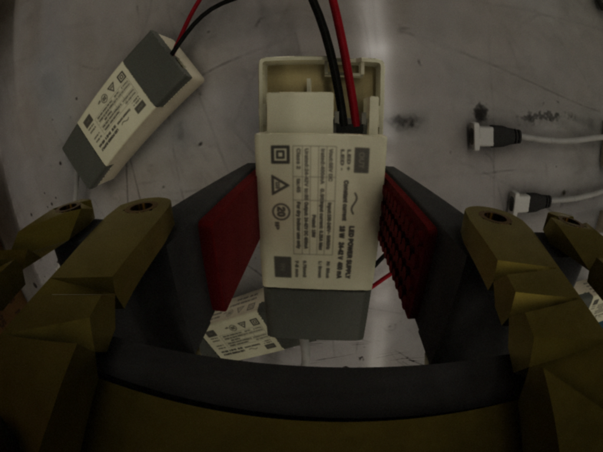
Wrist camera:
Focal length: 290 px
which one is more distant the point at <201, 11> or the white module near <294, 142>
point at <201, 11>
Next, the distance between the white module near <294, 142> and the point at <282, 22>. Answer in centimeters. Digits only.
11.0
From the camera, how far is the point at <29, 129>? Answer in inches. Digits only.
6.8
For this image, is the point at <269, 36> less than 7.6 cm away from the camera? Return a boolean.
false
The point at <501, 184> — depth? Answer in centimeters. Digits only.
16.4
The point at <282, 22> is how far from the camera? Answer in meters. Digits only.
0.140
